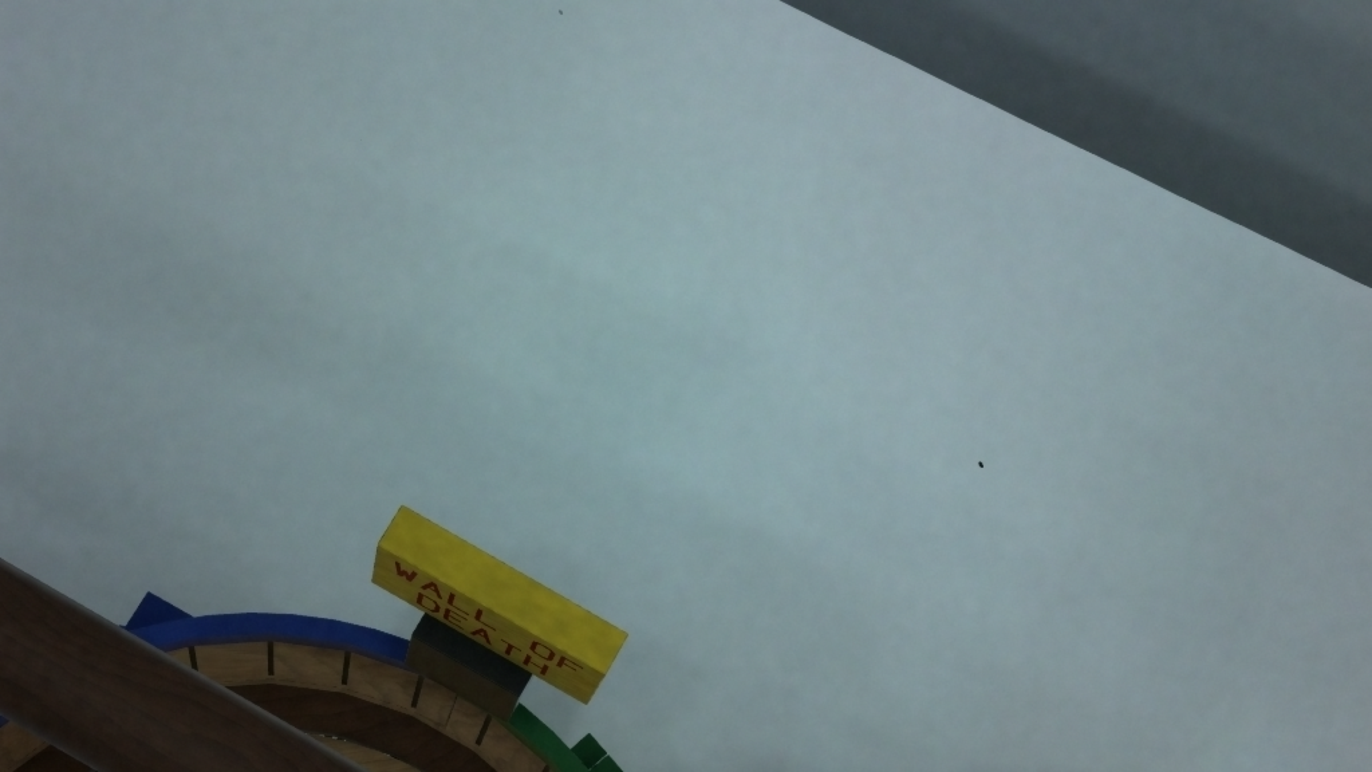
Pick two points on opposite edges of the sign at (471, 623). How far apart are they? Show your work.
True size ≈ 5.4 cm
Opposite edges: (374, 567), (594, 693)
Apparent size = √((594 - 374)² + (693 - 567)²) = 254 px
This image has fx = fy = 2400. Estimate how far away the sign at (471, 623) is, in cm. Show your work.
Depth = focal length × true size / apparent size = 2400 × 5.4 / 254 = 51.0 cm
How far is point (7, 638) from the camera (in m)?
0.46
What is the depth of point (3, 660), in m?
0.46
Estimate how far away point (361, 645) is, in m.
0.54
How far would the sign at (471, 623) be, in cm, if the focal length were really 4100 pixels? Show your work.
Depth = focal length × true size / apparent size = 4100 × 5.4 / 254 = 87.2 cm
